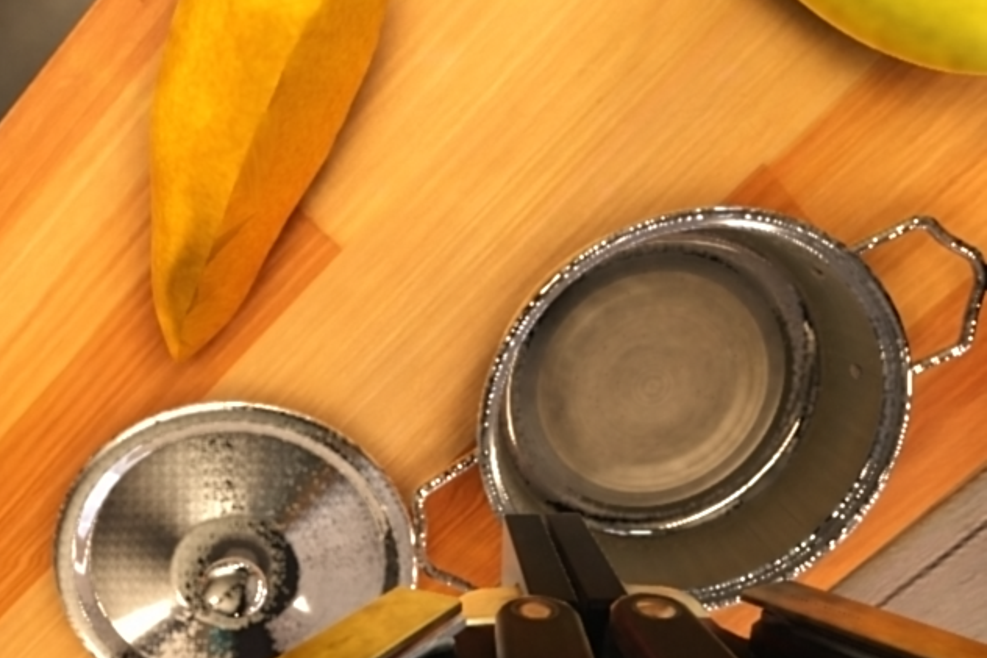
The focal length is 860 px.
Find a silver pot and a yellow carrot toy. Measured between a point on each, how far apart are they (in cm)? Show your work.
Silver pot: pixel (725, 463), depth ≈ 23.2 cm
Yellow carrot toy: pixel (277, 0), depth ≈ 15.4 cm
Difference across the image ≈ 14.2 cm
Depth difference = 23.2 − 15.4 = 7.8 cm
Straight-line distance = √(difference across the image² + depth difference²) = √(14.2² + 7.8²) = 16.2 cm
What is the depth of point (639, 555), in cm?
22.8
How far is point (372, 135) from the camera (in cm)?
20.1
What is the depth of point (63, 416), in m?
0.22
